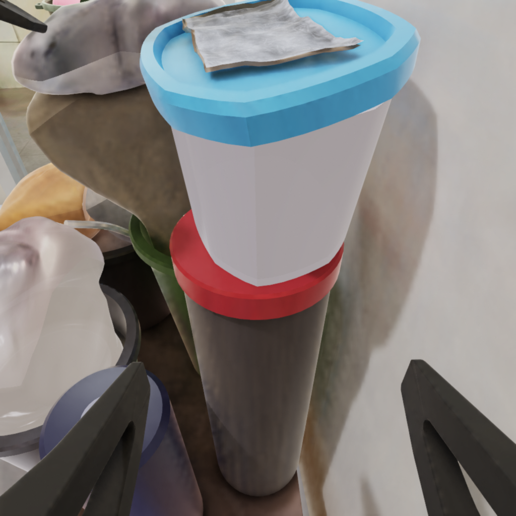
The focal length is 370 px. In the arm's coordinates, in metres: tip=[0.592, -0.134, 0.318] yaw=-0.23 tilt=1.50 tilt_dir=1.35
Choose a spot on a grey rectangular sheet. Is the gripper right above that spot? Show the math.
Grey rectangular sheet: pixel (269, 44)
Spot straight below the gripper: below the image
Offset right in the image ≈ -0.001 m
Offset up in the image ≈ 0.097 m
Image right, in the arm's axes = (cos(yaw), sin(yaw)) = (cos(-0.23), sin(-0.23)) = (0.974, -0.228)
Image up, in the arm's axes = (-sin(yaw), cos(yaw)) = (0.228, 0.974)
Move = offset right × image right + offset up × image up = -0.001 × (0.974, -0.228) + 0.097 × (0.228, 0.974) = (0.021, 0.095) m
New position = tip + move = (0.592, -0.134) + (0.021, 0.095) = (0.613, -0.039) m
Distance to move = √(0.021² + 0.095²) = 0.097 m
Lined up (within 0.02 m)? 0.097 ≥ 0.02, so no
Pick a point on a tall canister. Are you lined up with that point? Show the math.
Tall canister: pixel (278, 362)
Spot straight below the gripper: below the image
Offset right in the image ≈ 0.006 m
Offset up in the image ≈ 0.059 m
Image right, in the arm's axes = (cos(yaw), sin(yaw)) = (cos(-0.23), sin(-0.23)) = (0.974, -0.228)
Image up, in the arm's axes = (-sin(yaw), cos(yaw)) = (0.228, 0.974)
Move = offset right × image right + offset up × image up = 0.006 × (0.974, -0.228) + 0.059 × (0.228, 0.974) = (0.019, 0.056) m
New position = tip + move = (0.592, -0.134) + (0.019, 0.056) = (0.611, -0.078) m
Distance to move = √(0.019² + 0.056²) = 0.059 m
Lined up (within 0.02 m)? 0.059 ≥ 0.02, so no
